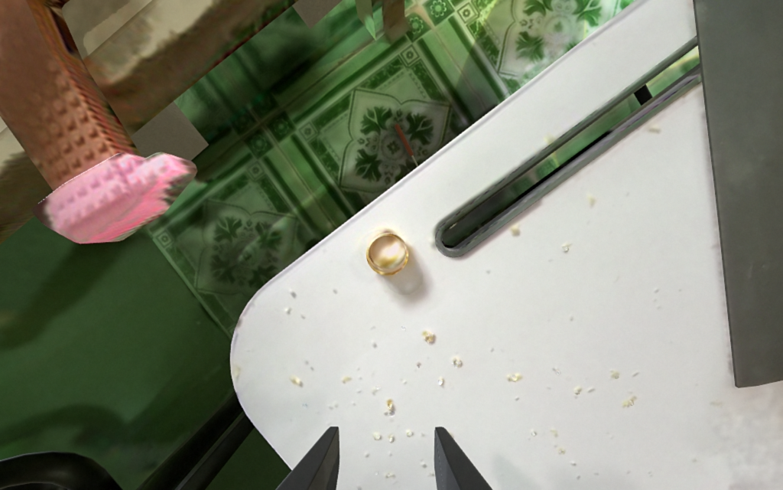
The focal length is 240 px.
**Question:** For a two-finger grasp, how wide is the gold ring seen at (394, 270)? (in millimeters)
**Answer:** 22 millimeters, roughly.

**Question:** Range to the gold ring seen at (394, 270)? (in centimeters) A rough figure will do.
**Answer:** Somewhere near 13 centimeters.

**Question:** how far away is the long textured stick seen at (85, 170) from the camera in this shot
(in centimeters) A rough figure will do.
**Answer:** The camera is 10 centimeters from the long textured stick seen at (85, 170).

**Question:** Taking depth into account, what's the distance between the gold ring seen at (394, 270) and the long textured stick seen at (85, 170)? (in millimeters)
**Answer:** approx 144 millimeters

